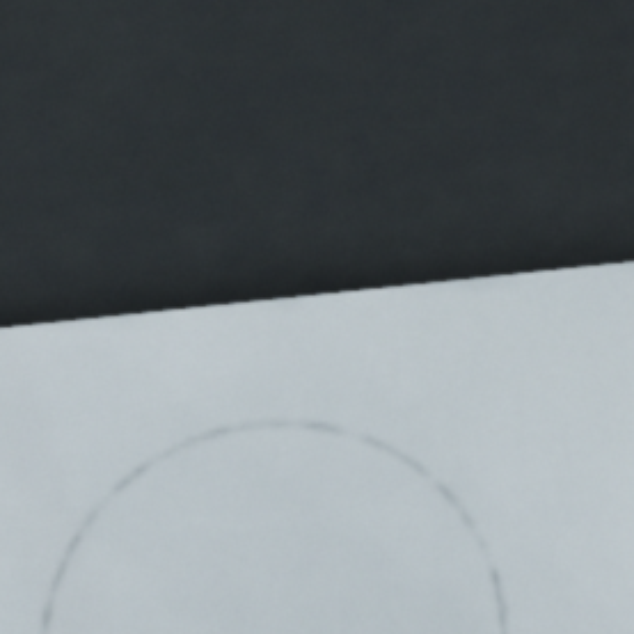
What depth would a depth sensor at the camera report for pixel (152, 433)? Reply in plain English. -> Relative to the camera, pixel (152, 433) sits at a depth of 8.7 inches.
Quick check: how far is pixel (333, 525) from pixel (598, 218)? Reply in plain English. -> distance from pixel (333, 525) to pixel (598, 218) is roughly 2.6 inches
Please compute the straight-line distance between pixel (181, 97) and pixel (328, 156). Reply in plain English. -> The direct distance between pixel (181, 97) and pixel (328, 156) works out to 1.0 inches.
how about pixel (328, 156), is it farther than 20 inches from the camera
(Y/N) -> N.
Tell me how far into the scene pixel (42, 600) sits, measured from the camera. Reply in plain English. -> The z-distance from the camera to pixel (42, 600) is 8.4 inches.
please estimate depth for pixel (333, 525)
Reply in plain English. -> The image puts pixel (333, 525) at a depth of 8.4 inches.
